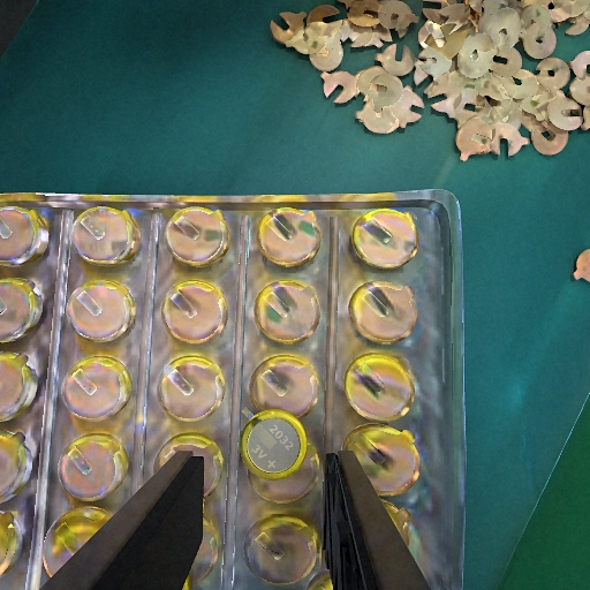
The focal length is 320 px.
<question>What's the 3D distance the surface at (332, 328) to the yellow rimmed round module near (279, 447)? Answer in inches.</question>
<answer>1.6</answer>
<question>Estimate the camera's range to the yellow rimmed round module near (279, 447). Answer in inches.</question>
<answer>3.9</answer>
<question>Could you estimate how far the surface at (332, 328) is from the camera? Answer in inches.</question>
<answer>4.2</answer>
<question>Does the surface at (420, 500) sit beyond the 6 inches mark from the camera? Reply YES or NO.</question>
<answer>NO</answer>
<question>What's the range from the camera to the surface at (110, 455)? Answer in inches.</question>
<answer>4.1</answer>
